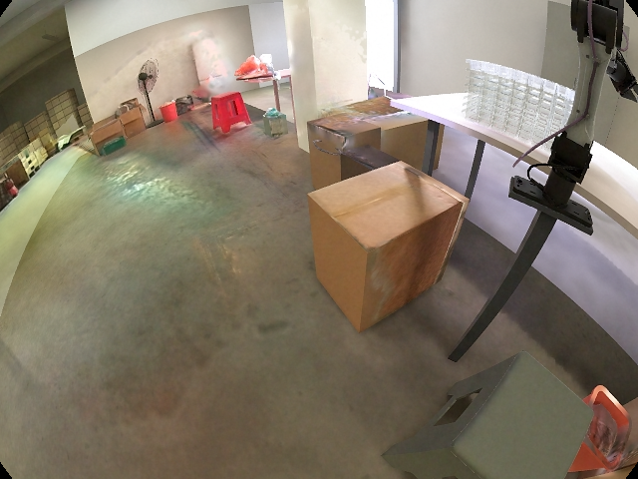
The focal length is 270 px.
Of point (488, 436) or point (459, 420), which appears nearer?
point (488, 436)

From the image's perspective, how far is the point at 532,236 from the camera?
457 mm

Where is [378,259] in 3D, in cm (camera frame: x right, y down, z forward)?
(17.3, 6.0, 76.9)

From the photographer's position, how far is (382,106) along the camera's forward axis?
1.88m

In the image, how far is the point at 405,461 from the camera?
0.54 m

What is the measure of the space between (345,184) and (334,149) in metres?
0.53

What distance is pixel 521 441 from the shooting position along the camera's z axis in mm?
306

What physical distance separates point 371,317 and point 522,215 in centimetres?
142.4

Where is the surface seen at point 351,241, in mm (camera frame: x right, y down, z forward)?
(95, 7, 782)

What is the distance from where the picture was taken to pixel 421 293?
1.15 m

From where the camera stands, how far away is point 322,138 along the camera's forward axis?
1.48 meters

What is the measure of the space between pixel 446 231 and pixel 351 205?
0.37m

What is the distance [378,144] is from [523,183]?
1128mm

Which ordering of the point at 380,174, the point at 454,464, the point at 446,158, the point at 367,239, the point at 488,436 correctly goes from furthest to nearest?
the point at 446,158
the point at 380,174
the point at 367,239
the point at 454,464
the point at 488,436

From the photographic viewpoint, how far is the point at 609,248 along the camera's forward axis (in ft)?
3.83

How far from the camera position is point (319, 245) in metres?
1.05

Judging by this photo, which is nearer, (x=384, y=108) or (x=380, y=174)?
(x=380, y=174)
